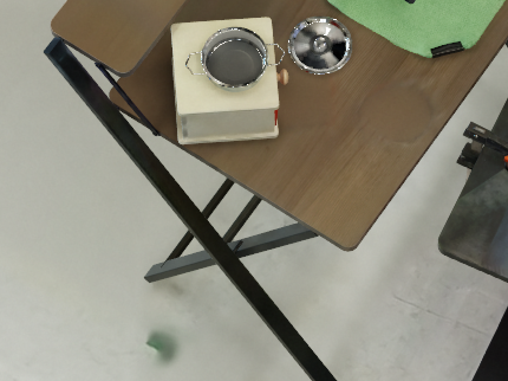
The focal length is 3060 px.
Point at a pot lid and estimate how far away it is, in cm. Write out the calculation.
Position in the image: (317, 34)
Edges: (288, 44), (353, 44)
Span in the image = 353 − 288 = 65 px
Real span ≈ 9.8 cm
Distance from the camera = focal length × real span / span in the image = 3060 × 9.8 / 65 = 461.4 cm
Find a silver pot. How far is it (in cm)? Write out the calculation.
Position in the image: (240, 47)
Edges: (220, 88), (249, 29)
Span in the image = √((249 − 220)² + (88 − 29)²) = 66 px
Real span ≈ 9.8 cm
Distance from the camera = focal length × real span / span in the image = 3060 × 9.8 / 66 = 454.4 cm
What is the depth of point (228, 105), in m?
4.48
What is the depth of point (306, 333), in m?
5.23
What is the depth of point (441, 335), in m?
5.23
